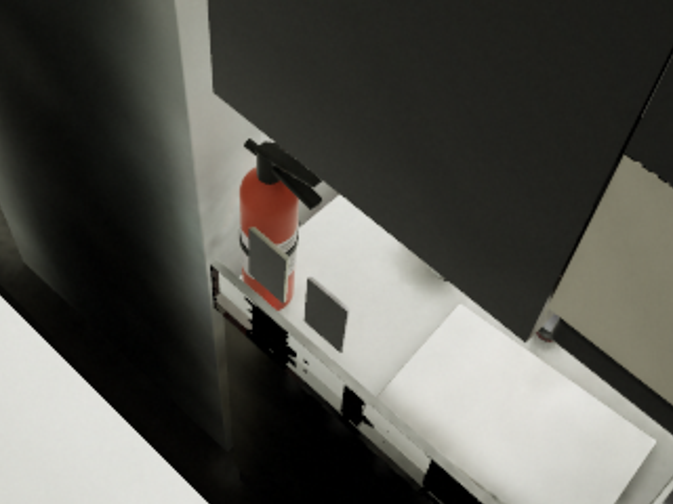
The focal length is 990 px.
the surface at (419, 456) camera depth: 1.4 m
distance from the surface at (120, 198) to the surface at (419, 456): 0.7 m
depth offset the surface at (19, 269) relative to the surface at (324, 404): 1.1 m
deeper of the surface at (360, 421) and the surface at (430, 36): the surface at (360, 421)
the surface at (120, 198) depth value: 1.7 m
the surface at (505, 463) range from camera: 1.4 m
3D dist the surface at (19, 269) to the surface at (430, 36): 2.0 m
